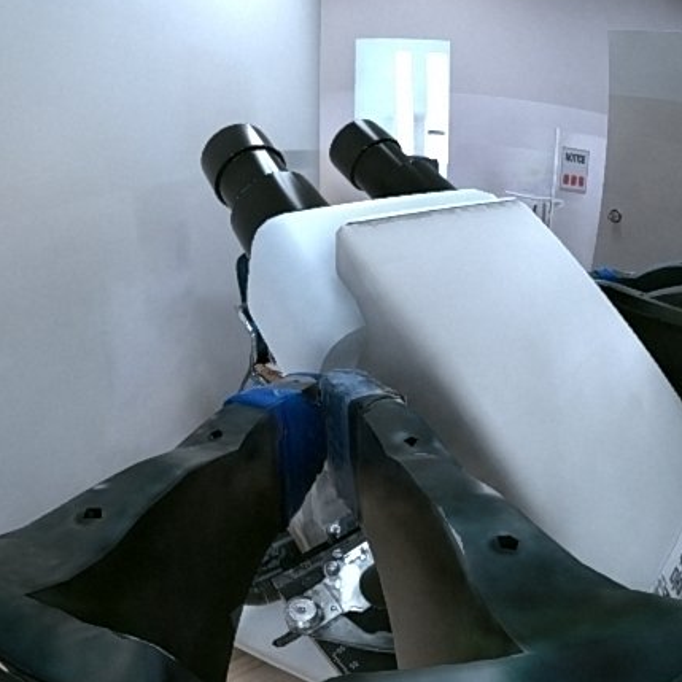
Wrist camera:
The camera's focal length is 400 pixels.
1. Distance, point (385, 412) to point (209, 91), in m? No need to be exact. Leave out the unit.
1.50
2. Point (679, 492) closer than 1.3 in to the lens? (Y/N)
N.
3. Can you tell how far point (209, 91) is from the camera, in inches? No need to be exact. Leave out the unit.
46
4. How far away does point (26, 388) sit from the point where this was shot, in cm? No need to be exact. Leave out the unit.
71
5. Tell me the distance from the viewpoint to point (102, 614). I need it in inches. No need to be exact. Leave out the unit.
1
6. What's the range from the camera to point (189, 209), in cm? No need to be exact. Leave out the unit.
124
